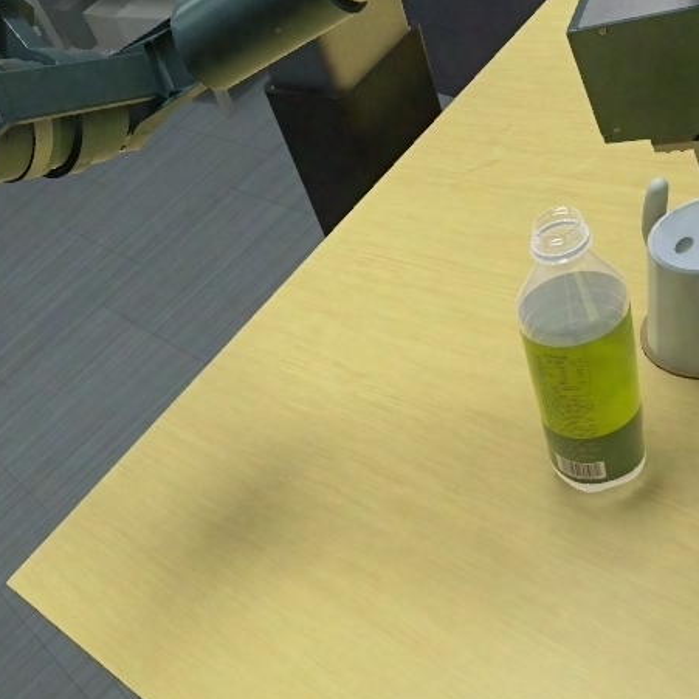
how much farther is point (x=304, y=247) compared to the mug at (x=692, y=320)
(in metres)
It's 1.65 m deeper.
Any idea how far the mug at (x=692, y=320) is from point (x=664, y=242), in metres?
Around 0.07 m, point to point.
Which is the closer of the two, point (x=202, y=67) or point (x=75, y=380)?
I'd say point (x=202, y=67).
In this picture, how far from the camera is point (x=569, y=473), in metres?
Approximately 0.64 m.
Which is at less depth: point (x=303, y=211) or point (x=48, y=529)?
The closer one is point (x=48, y=529).
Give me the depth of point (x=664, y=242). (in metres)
I'd say 0.70 m.
